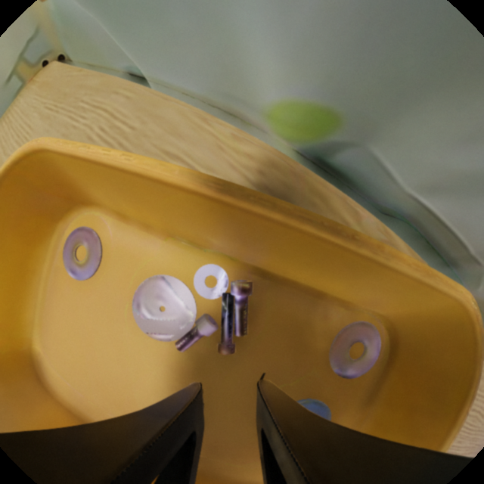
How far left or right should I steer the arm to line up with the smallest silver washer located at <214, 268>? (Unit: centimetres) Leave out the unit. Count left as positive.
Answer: 0.9
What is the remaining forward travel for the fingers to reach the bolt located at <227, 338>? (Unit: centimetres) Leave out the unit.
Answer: 2.7
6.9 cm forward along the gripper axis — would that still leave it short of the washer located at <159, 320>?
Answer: Nope
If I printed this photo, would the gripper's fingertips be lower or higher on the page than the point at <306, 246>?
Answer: Lower
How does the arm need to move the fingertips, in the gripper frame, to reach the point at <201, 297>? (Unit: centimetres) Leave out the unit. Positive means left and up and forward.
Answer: [1.5, 2.8, 3.6]
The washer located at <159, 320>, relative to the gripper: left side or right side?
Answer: left
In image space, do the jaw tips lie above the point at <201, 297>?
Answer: Nope
